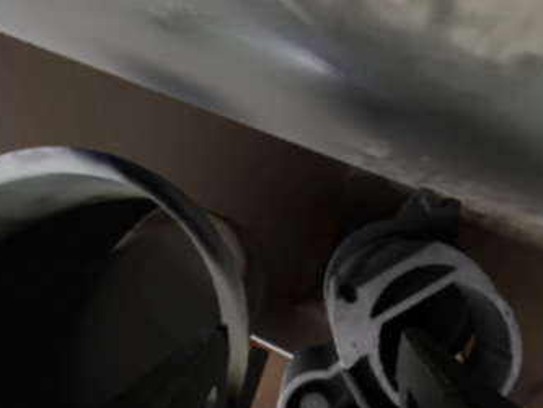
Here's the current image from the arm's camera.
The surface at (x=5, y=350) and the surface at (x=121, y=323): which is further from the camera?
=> The surface at (x=121, y=323)
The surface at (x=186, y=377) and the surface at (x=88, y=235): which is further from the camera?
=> The surface at (x=88, y=235)
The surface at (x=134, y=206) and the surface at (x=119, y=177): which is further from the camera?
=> The surface at (x=134, y=206)
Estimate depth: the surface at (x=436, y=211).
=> 254 mm
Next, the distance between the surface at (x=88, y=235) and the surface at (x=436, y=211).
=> 212 mm
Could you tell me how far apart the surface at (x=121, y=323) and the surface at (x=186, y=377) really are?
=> 215 mm
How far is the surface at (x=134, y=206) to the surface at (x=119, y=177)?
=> 96 mm
